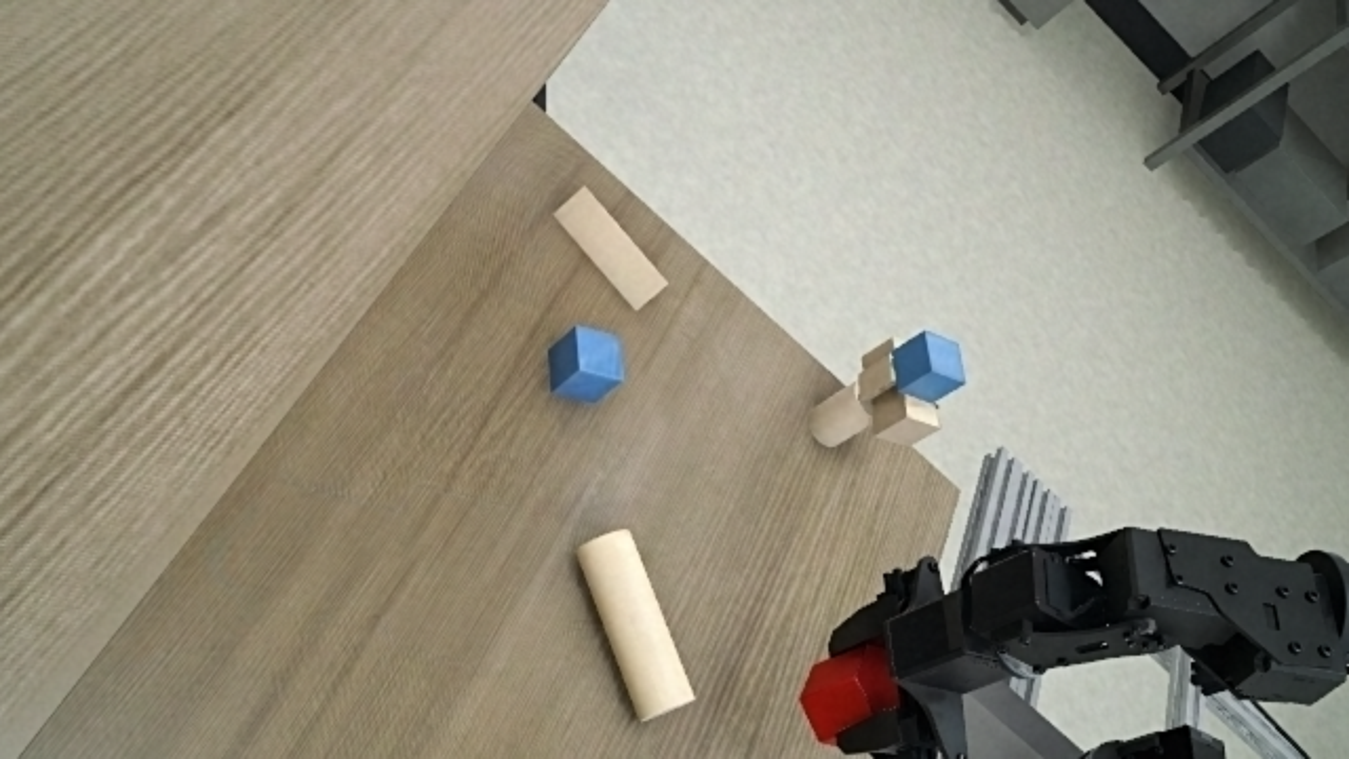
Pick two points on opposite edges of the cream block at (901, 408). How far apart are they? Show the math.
Real size ≈ 6.7 cm
Opposite edges: (871, 350), (918, 441)
Apparent size = √((918 - 871)² + (441 - 350)²) = 102 px
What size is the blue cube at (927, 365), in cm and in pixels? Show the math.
Real size ≈ 4.7 cm
Opposite edges: (921, 331), (934, 402)
Apparent size = √((934 - 921)² + (402 - 331)²) = 72 px
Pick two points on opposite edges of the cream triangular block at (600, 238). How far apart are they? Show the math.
Real size ≈ 7.9 cm
Opposite edges: (568, 200), (651, 297)
Apparent size = √((651 - 568)² + (297 - 200)²) = 128 px
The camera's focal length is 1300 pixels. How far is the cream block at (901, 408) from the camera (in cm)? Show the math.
Depth = focal length · real size / apparent size = 1300 · 6.7 / 102 = 85.4 cm
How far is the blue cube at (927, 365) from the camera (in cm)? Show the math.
Depth = focal length · real size / apparent size = 1300 · 4.7 / 72 = 84.9 cm
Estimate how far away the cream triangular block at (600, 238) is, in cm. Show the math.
Depth = focal length · real size / apparent size = 1300 · 7.9 / 128 = 80.2 cm
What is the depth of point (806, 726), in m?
0.741
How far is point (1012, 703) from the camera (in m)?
0.856
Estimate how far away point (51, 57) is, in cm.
47.8
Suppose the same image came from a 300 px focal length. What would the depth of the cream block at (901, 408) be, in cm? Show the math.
Depth = focal length · real size / apparent size = 300 · 6.7 / 102 = 19.7 cm
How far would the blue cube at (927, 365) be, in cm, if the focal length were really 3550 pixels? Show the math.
Depth = focal length · real size / apparent size = 3550 · 4.7 / 72 = 231.7 cm
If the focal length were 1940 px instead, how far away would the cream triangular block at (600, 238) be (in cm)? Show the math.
Depth = focal length · real size / apparent size = 1940 · 7.9 / 128 = 119.7 cm
